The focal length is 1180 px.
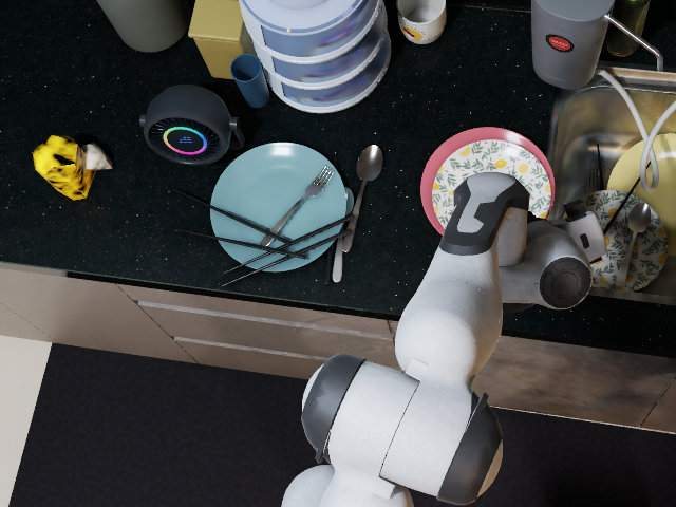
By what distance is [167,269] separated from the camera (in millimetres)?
2029

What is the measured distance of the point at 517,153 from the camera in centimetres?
199.8

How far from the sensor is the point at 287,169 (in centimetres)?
205.4

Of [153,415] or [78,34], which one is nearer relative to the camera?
[78,34]

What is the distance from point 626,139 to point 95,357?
55.23 inches

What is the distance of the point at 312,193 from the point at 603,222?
568mm

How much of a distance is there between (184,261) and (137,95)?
1.101ft

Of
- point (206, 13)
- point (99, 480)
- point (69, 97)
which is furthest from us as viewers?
point (99, 480)

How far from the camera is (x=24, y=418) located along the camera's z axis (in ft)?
9.405

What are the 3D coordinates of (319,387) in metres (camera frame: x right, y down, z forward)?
(-0.019, 0.139, 1.224)

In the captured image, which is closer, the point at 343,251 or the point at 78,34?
the point at 343,251

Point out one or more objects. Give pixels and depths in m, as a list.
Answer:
- table fan [167, 124]: 1.952 m
- grey water purifier [579, 44]: 1.877 m
- blue cup [241, 73]: 2.056 m

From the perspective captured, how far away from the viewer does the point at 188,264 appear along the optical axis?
2.028 m

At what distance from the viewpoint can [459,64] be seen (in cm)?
208.4

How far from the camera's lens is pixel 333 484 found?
1.261 metres

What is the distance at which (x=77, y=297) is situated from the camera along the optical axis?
7.533 ft

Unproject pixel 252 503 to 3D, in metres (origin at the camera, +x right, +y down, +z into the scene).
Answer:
(-0.198, 0.581, 2.734)

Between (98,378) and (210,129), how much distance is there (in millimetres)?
1100
